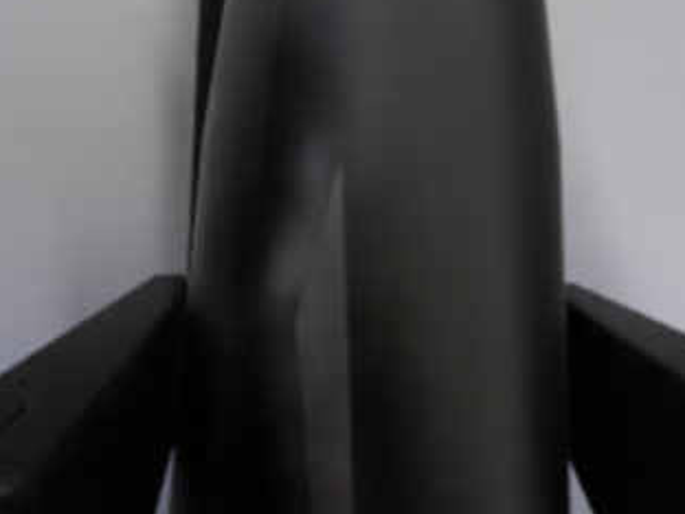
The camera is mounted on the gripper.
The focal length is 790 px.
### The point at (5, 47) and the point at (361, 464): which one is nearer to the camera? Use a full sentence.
For the point at (5, 47) versus the point at (361, 464), closer to the camera is the point at (361, 464).

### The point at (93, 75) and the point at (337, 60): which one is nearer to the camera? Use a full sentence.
For the point at (93, 75) versus the point at (337, 60), closer to the camera is the point at (337, 60).

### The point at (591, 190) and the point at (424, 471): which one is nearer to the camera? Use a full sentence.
For the point at (591, 190) versus the point at (424, 471), closer to the camera is the point at (424, 471).

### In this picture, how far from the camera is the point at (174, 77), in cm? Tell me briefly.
The point at (174, 77) sits 15.6 centimeters from the camera.

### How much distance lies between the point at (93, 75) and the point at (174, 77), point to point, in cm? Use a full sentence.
The real-world distance between the point at (93, 75) and the point at (174, 77) is approximately 1.7 centimeters.

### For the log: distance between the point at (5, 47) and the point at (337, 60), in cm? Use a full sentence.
The direct distance between the point at (5, 47) and the point at (337, 60) works out to 10.1 centimeters.

